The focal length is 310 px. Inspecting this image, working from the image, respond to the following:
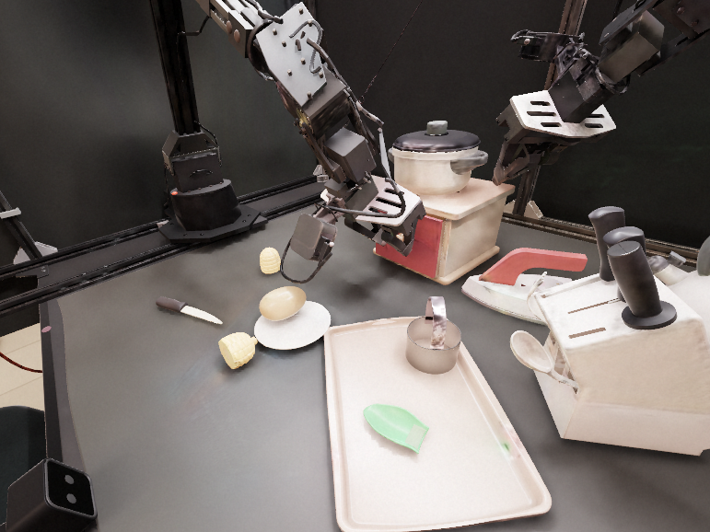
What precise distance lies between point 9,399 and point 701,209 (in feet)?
7.18

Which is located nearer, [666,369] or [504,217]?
[666,369]

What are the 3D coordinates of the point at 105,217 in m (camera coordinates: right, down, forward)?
(-0.567, -0.102, 0.654)

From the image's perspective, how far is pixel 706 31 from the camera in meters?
0.31

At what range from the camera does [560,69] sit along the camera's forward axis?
398 millimetres

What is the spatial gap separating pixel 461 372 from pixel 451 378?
0.56 inches

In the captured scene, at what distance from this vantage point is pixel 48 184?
568 mm

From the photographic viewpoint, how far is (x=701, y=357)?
210 mm

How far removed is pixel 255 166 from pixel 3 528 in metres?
0.83

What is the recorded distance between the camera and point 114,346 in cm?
36.6

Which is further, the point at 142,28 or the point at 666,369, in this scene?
the point at 142,28

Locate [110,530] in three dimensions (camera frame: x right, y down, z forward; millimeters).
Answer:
(-185, 200, 196)

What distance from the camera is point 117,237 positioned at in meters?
0.65

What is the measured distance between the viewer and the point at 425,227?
44.2 cm

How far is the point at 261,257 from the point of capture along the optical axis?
1.649ft

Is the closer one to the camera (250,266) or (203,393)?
(203,393)

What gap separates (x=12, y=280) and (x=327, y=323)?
0.69 meters
